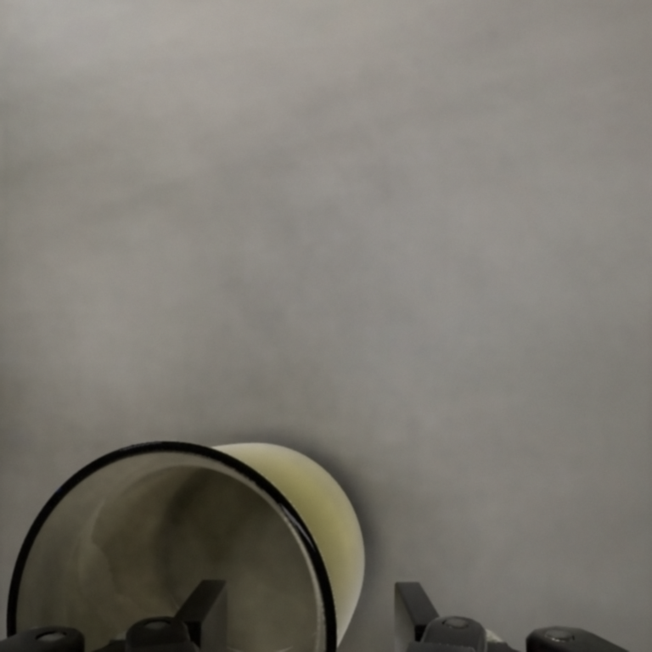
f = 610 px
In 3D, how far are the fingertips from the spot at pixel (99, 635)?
8.0 cm
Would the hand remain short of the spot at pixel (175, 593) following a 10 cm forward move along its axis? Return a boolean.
false
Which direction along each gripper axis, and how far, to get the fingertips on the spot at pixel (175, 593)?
5.6 cm left; 1.6 cm down; 7.8 cm forward
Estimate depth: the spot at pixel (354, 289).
25.2 cm
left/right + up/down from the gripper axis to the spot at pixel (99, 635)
7.0 cm left; 1.7 cm down
